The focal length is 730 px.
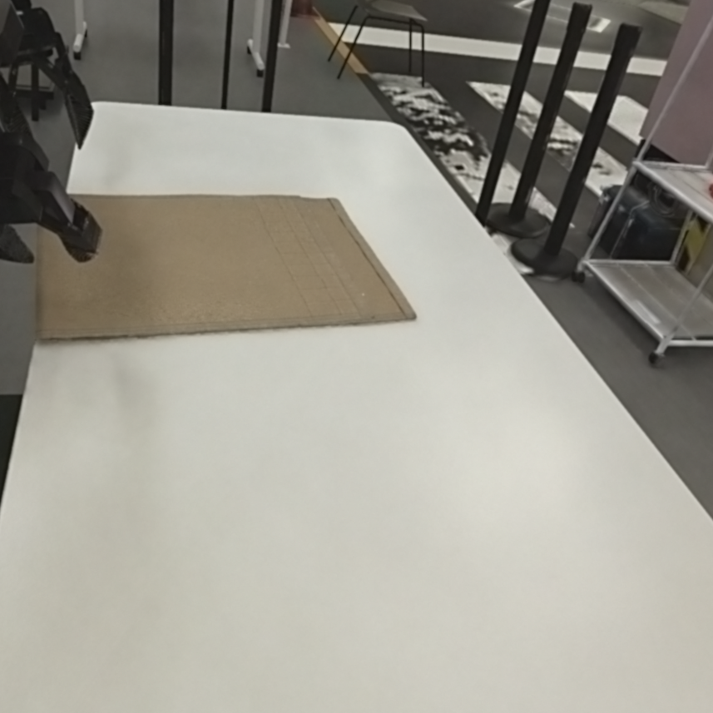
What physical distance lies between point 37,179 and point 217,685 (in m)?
0.40

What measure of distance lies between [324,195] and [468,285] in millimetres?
294

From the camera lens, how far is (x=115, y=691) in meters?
0.45

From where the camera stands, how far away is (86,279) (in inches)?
31.64

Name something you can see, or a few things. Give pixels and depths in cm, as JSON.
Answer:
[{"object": "brown rectangular sheet", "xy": [212, 269], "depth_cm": 86.7}]

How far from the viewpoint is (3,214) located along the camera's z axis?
56.2 centimetres

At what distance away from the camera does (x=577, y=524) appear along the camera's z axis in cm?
62.9

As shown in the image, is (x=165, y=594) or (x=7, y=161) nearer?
(x=165, y=594)

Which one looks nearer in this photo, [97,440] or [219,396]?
[97,440]

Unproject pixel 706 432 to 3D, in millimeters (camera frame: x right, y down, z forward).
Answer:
(1018, 220, 2148)

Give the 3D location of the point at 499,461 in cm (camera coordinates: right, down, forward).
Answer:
(13.2, 9.7, 67.8)

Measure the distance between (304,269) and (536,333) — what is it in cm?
29.1

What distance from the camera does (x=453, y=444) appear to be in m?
0.69

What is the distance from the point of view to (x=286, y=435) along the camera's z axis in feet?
2.17

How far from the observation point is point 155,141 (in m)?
1.17

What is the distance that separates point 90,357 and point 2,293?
5.359 ft

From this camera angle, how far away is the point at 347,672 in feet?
1.59

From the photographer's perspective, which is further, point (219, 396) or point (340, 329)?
point (340, 329)
